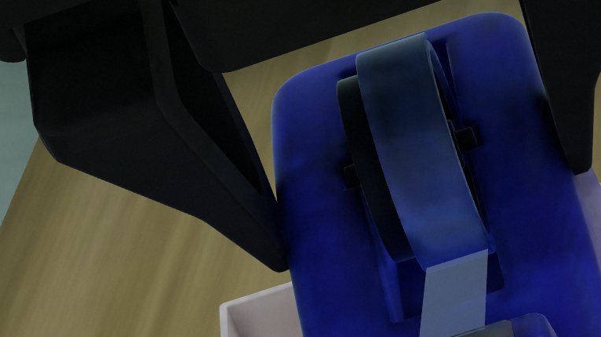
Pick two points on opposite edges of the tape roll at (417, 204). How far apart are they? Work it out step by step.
True span ≈ 4.0 cm
Opposite edges: (375, 47), (444, 262)
Span in the image = √((444 − 375)² + (262 − 47)²) = 226 px
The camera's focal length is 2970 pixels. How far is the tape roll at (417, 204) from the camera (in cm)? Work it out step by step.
Distance from the camera = focal length × true span ÷ span in the image = 2970 × 4.0 ÷ 226 = 52.6 cm
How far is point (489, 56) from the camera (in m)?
0.54
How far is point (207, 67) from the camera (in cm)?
46.4
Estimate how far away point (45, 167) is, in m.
0.86
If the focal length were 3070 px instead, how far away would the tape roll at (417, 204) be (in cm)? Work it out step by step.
Distance from the camera = focal length × true span ÷ span in the image = 3070 × 4.0 ÷ 226 = 54.3 cm
